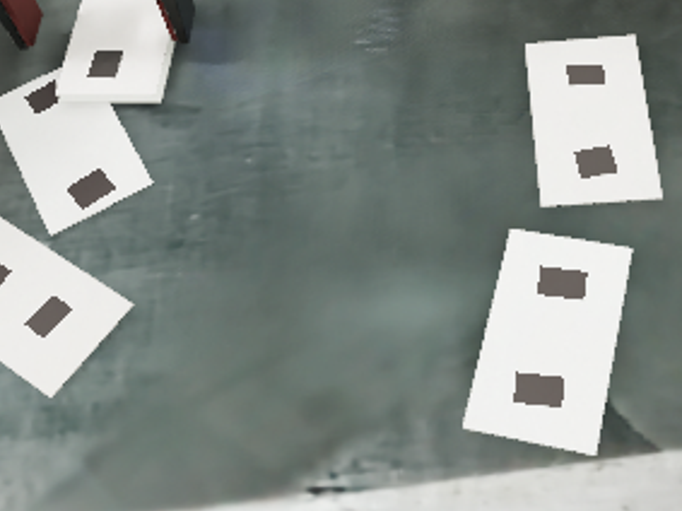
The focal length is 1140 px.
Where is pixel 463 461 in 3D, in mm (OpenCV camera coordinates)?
(46, 77, 425)

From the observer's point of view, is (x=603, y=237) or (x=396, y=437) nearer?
(x=396, y=437)

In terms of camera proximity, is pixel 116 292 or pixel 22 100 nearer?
pixel 116 292

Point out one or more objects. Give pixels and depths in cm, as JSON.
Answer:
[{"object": "white card", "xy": [121, 54], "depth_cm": 54.8}]

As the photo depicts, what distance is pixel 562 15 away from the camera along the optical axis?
52.9 centimetres

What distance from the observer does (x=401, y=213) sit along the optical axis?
486mm

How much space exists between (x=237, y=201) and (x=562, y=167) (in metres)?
0.142

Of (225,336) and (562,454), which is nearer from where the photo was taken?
(562,454)

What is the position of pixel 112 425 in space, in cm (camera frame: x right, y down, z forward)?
(-9.0, 6.7, 45.5)

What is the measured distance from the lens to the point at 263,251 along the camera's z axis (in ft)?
1.594

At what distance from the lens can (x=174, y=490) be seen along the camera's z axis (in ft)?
1.432

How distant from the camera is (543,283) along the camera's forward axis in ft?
1.495

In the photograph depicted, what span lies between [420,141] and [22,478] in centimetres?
21.7

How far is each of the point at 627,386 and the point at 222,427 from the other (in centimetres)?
15.7

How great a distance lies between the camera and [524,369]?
438 millimetres

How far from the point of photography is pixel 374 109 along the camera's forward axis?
51.6 centimetres

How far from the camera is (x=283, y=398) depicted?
44.9 centimetres

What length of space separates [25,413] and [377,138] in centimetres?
18.9
